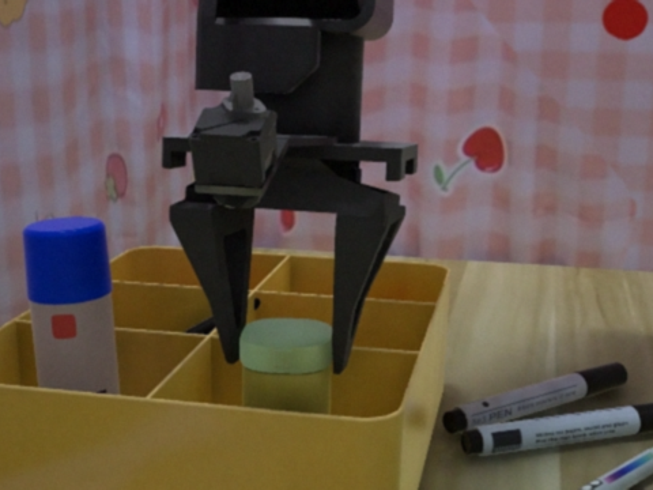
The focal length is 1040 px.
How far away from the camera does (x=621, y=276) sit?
3.133 feet

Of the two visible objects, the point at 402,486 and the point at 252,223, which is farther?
the point at 252,223

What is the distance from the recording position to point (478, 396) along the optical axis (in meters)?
0.66

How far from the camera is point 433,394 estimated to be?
1.905 feet

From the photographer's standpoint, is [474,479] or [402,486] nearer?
[402,486]

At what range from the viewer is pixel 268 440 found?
1.399 ft

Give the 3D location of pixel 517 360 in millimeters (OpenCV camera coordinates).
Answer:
(134, 80, 732)

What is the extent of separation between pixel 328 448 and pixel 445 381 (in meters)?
0.28

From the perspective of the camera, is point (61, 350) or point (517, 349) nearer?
point (61, 350)

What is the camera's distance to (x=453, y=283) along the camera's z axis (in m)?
0.93

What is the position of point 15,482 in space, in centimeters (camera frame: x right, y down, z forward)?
(-13.7, 10.5, 45.6)

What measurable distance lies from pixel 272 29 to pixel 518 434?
0.915 ft

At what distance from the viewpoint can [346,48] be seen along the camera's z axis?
431 millimetres

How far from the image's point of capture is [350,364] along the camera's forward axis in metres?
0.51

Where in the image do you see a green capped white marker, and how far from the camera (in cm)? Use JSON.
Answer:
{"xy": [626, 470], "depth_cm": 53.4}

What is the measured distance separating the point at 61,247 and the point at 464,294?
19.46 inches

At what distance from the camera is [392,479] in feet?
1.41

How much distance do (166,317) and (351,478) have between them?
222 mm
